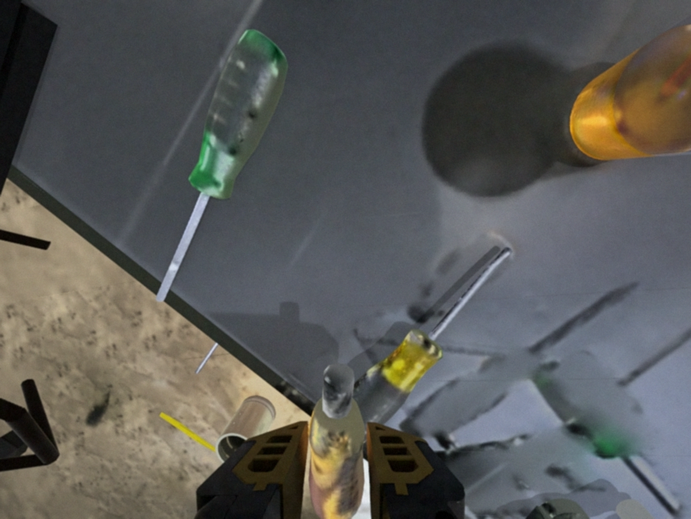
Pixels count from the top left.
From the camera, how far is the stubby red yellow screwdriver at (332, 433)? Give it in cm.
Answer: Measured from the camera, the stubby red yellow screwdriver at (332, 433) is 10.4 centimeters away.
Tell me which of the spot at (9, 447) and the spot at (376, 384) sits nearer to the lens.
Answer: Measured from the camera, the closer of the spot at (9, 447) and the spot at (376, 384) is the spot at (376, 384).
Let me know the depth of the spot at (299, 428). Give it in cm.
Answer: The spot at (299, 428) is at a depth of 12.2 centimeters.
